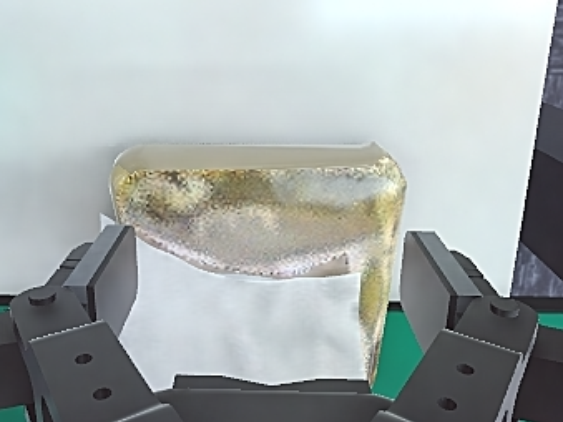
The spot at (x=216, y=83) has a depth from the camera of 25.4 cm.
Looking at the spot at (x=251, y=245) and the spot at (x=175, y=392), what sits nearer the lens is the spot at (x=175, y=392).
Measured from the camera, the spot at (x=517, y=78) is 25.8 cm away.
The spot at (x=515, y=19) appears at a camera distance of 24.8 cm.
Relative to the camera, the spot at (x=314, y=186) sits at a depth of 23.4 cm.
